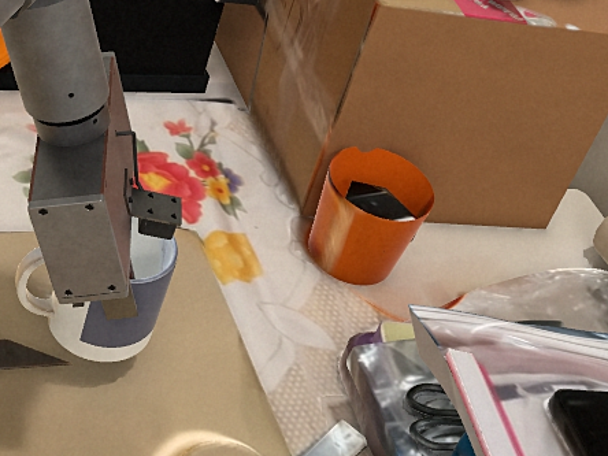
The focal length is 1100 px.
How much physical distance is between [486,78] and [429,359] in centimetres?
41.7

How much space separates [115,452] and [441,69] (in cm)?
44.4

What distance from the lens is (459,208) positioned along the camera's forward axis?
3.750 feet

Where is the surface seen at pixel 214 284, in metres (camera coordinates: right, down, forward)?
(-0.080, 0.050, 0.984)

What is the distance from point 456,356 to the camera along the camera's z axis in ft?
2.104

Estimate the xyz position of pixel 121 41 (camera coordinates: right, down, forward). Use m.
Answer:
(-0.183, -0.187, 1.114)

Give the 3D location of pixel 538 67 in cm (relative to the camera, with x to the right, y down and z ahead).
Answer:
(22.1, -15.1, 102.8)

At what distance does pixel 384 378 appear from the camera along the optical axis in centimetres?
86.0

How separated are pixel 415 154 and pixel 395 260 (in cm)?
11.2

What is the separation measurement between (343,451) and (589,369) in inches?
10.49

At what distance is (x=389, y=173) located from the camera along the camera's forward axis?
1064 millimetres

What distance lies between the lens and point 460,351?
2.163 feet

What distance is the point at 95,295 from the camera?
0.691m

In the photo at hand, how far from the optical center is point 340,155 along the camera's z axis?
1.034 m

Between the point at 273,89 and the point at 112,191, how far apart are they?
18.86 inches

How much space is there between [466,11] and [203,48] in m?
0.314

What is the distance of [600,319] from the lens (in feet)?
3.392

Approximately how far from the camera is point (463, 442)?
668mm
